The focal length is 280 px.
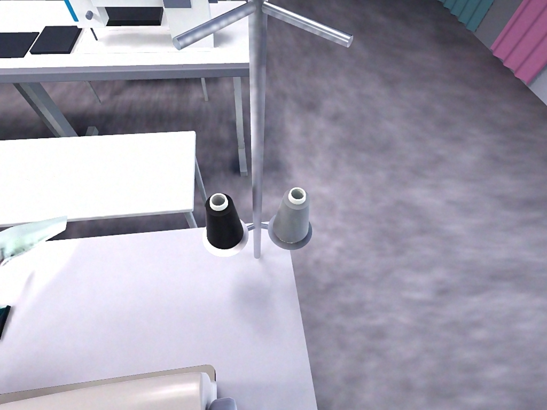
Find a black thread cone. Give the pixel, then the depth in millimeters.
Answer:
(224, 231), 438 millimeters

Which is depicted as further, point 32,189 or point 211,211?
point 32,189

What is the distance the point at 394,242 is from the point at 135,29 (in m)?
1.638

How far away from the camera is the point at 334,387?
3.782 feet

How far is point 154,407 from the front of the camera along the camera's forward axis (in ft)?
1.034

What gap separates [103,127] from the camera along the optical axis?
1.910m

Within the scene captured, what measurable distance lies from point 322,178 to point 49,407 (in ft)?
5.282

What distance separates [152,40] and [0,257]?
975mm

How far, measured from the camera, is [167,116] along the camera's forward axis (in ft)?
6.588

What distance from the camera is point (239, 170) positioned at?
5.793 ft

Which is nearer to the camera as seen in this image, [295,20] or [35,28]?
[295,20]

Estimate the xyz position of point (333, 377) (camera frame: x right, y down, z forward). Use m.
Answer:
(0.256, 0.734, 1.173)

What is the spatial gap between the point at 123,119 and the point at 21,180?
1.111m

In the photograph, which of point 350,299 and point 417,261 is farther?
point 417,261

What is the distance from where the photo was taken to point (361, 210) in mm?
1644

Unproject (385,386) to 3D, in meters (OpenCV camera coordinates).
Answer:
(0.473, 0.767, 1.164)

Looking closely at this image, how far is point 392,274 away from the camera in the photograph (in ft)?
4.713

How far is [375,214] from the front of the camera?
163.4 cm

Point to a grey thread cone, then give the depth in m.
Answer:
(288, 222), 0.449 m
